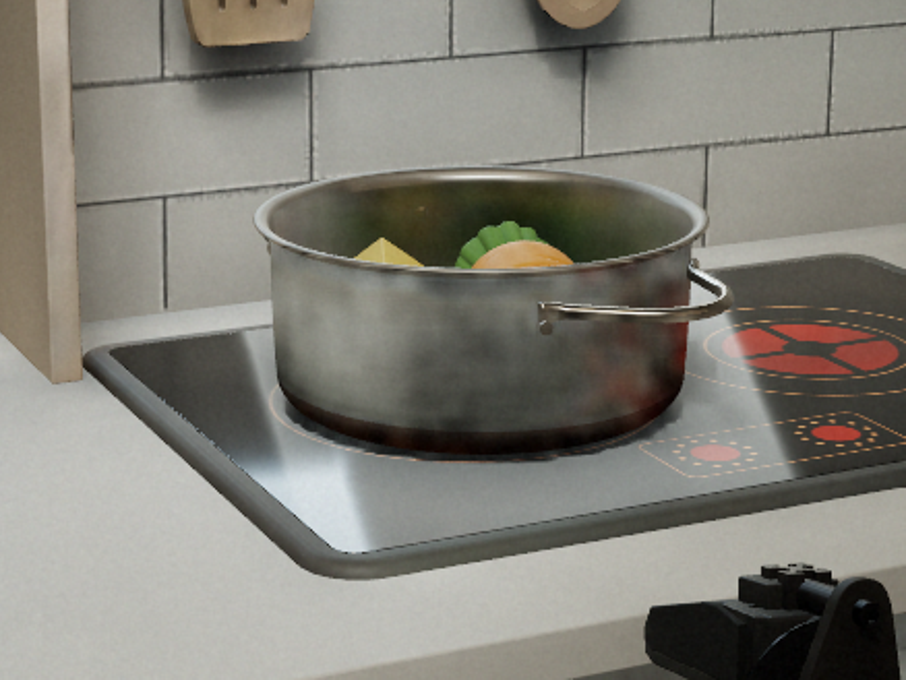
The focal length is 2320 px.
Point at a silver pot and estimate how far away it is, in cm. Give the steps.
Location: (344, 373)
Endpoints: (273, 310), (727, 310)
Size in the image = 727 - 273 = 454 px
Real size ≈ 11.9 cm
Distance from the camera = focal length × real size / size in the image = 2320 × 11.9 / 454 = 60.8 cm
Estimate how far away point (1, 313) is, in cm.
71.2
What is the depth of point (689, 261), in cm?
61.1
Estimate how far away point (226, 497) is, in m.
0.574
